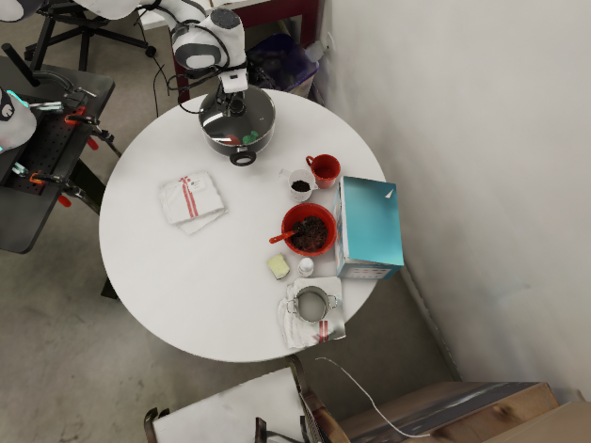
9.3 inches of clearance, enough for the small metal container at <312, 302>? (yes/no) Yes
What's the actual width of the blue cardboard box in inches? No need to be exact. Approximately 7 inches
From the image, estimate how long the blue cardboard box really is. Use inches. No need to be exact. Approximately 11 inches
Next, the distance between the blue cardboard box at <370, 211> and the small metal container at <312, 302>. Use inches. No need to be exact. Approximately 12 inches
